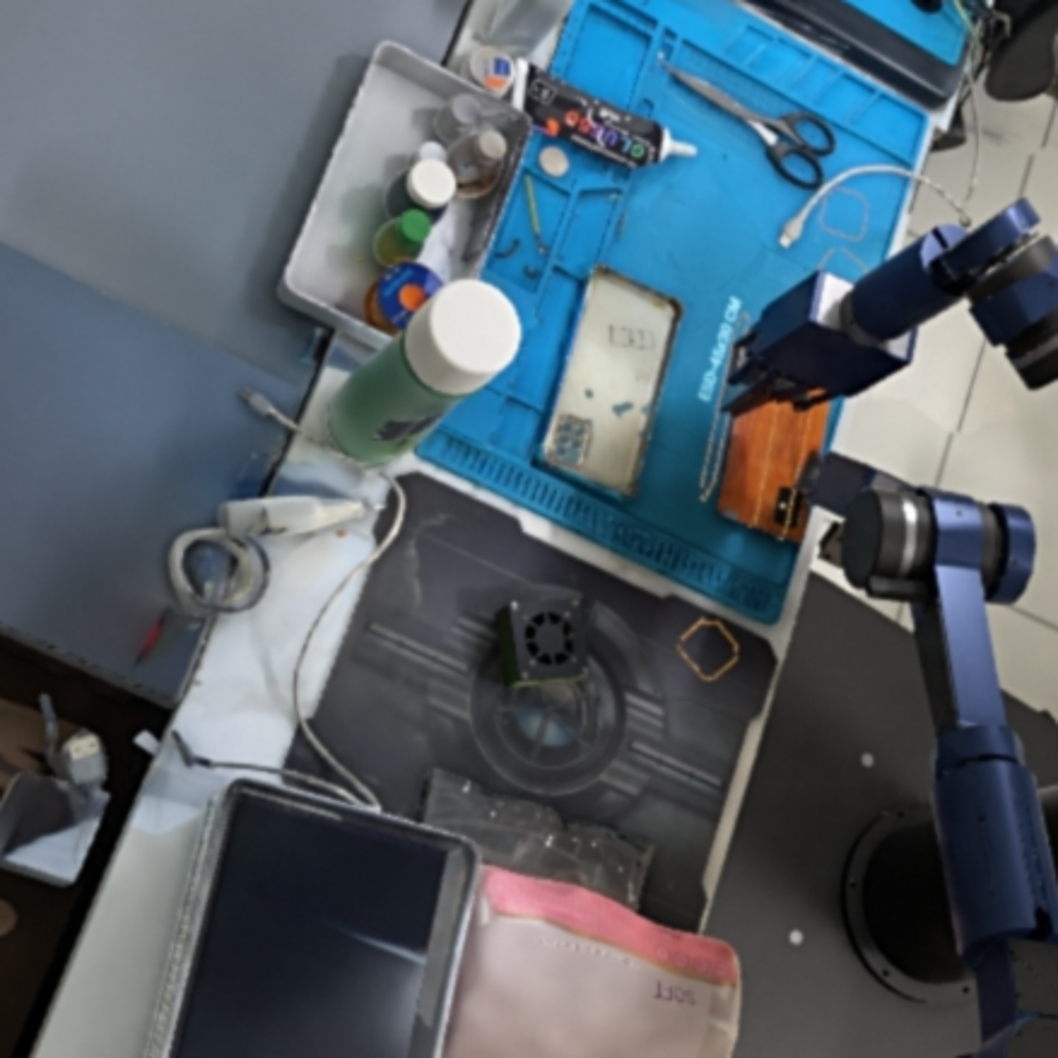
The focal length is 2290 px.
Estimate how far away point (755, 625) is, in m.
1.714
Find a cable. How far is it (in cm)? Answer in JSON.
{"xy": [244, 396], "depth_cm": 158.8}
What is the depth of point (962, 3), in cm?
187.6
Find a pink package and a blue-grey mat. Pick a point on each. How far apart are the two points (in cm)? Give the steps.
Pink package: pixel (603, 974), depth ≈ 150.0 cm
Blue-grey mat: pixel (44, 422), depth ≈ 153.3 cm
Gap across the image ≈ 52.1 cm
Depth gap = 153.3 - 150.0 = 3.3 cm
Total distance = √(gap across the image² + depth gap²) = √(52.1² + 3.3²) = 52.2 cm
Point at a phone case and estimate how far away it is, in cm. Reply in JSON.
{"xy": [625, 381], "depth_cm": 170.8}
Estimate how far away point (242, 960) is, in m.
1.435
